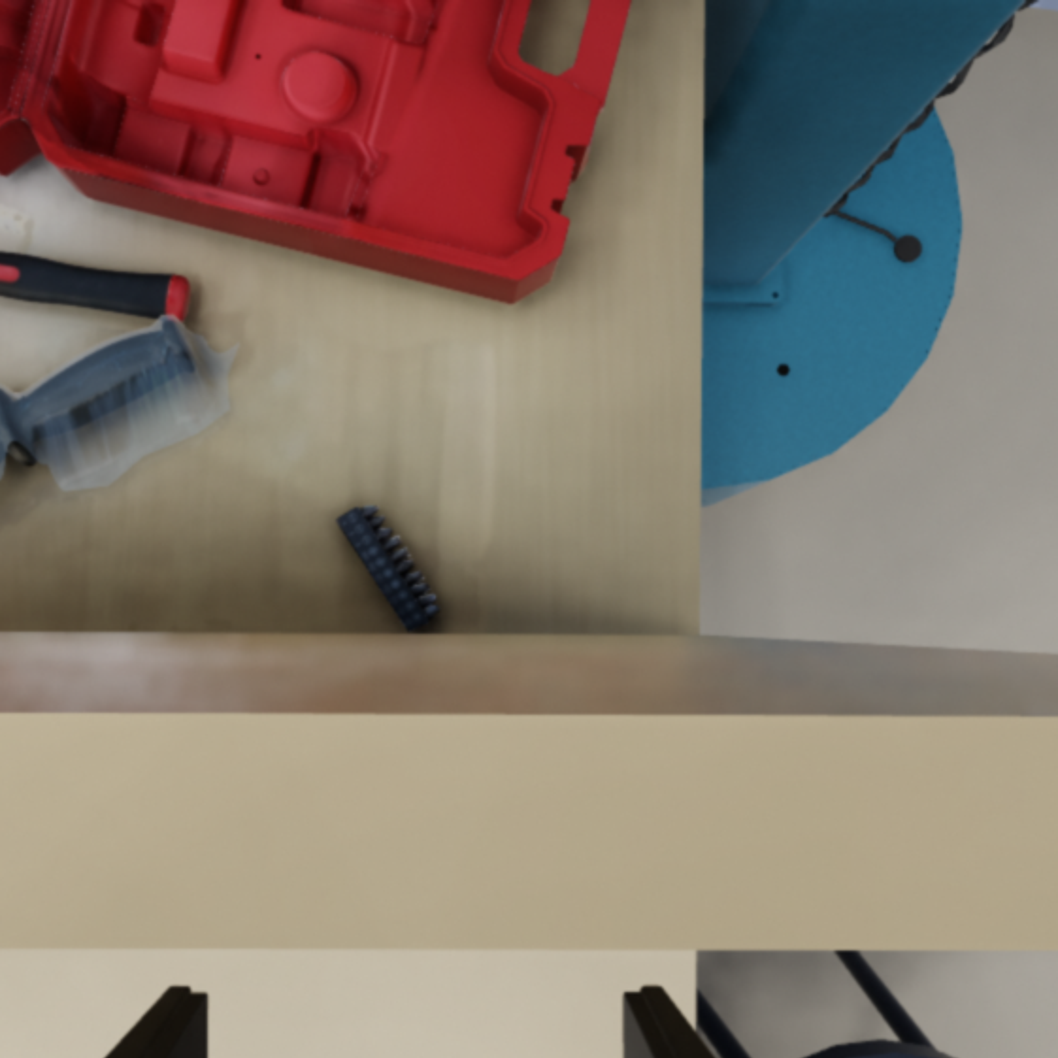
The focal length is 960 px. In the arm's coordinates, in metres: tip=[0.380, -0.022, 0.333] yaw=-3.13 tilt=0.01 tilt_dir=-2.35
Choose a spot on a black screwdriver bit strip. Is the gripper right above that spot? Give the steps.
Black screwdriver bit strip: pixel (351, 523)
Spot straight below the gripper: (431, 759)
Error right in the picture ≈ -0.043 m
Error up in the picture ≈ 0.129 m
Picture right, in the arm's axes = (cos(yaw), sin(yaw)) = (cos(-3.13), sin(-3.13)) = (-1.000, -0.012)
Picture up, in the arm's axes = (-sin(yaw), cos(yaw)) = (0.012, -1.000)
Move = error right × picture right + error up × picture up = -0.043 × (-1.000, -0.012) + 0.129 × (0.012, -1.000) = (0.045, -0.128) m
Goal = tip + move = (0.380, -0.022) + (0.045, -0.128) = (0.425, -0.150) m
Length of the move = √(0.045² + (-0.128)²) = 0.136 m
Lined up (within 0.02 m)? 0.136 ≥ 0.02, so no
